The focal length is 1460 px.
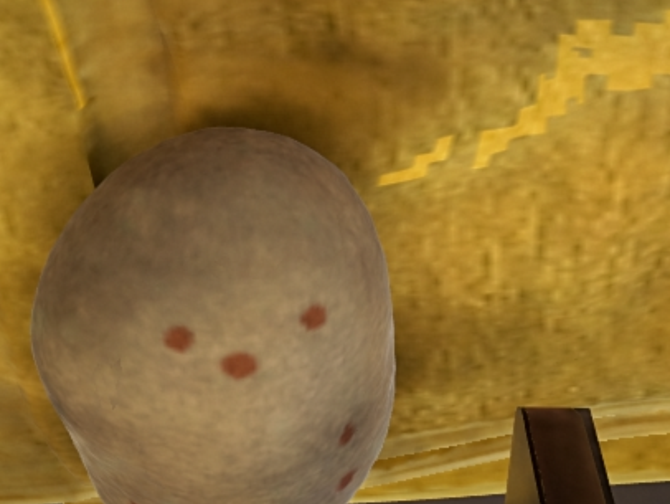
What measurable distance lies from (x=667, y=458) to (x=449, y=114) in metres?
0.094

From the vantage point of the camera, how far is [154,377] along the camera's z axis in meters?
0.155

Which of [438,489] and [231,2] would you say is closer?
[231,2]

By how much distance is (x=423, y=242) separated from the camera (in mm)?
191

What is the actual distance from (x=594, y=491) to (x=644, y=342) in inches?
2.87

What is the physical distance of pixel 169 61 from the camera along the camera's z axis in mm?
175

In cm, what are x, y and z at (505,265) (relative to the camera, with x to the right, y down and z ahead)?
(2.3, 0.2, 19.6)

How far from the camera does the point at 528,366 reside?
211 mm

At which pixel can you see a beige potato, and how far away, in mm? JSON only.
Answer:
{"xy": [164, 339], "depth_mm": 154}

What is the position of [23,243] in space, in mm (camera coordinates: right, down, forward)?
(-39, -1, 184)

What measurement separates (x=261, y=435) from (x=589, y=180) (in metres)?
0.057

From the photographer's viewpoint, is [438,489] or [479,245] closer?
[479,245]

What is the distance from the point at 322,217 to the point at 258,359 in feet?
0.055

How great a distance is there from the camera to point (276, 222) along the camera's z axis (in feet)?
0.505

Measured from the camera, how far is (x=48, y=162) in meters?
0.179

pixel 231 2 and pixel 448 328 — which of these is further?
pixel 448 328

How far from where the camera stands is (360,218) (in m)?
0.162

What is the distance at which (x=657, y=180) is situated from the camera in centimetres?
18.9
